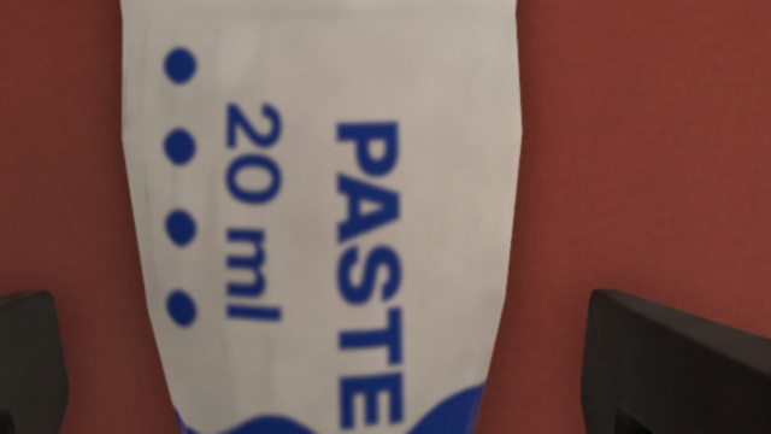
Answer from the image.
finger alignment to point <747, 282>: 0.052 metres right; 0.001 metres up.
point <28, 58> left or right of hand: Left.
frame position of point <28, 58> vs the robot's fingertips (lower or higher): Higher.
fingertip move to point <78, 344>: 0.032 metres left; 0.007 metres down; 0.011 metres forward.
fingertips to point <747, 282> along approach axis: 0.013 metres.
